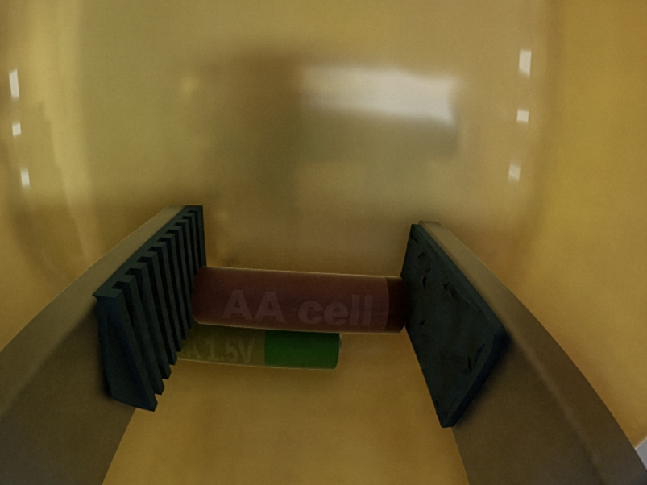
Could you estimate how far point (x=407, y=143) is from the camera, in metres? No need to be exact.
Point (x=407, y=143) sits about 0.07 metres away.
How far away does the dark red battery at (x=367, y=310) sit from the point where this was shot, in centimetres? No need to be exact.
Roughly 7 centimetres.
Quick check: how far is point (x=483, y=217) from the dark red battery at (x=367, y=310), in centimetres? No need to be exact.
Close to 4 centimetres.
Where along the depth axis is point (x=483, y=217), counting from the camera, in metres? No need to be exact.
It's about 0.08 metres away.
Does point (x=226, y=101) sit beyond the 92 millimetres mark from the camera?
Nope.
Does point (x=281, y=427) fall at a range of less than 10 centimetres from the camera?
Yep.
